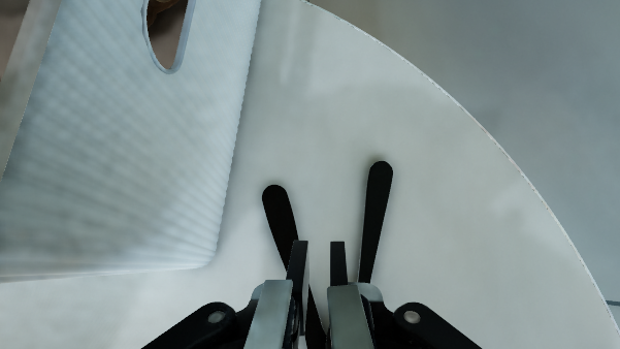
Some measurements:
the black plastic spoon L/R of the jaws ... Right
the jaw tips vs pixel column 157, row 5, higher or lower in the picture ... Lower
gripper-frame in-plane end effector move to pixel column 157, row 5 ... 13 cm left, 13 cm up
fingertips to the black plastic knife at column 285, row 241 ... 8 cm
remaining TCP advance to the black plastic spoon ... 9 cm
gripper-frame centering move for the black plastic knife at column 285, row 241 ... 3 cm left, 3 cm down
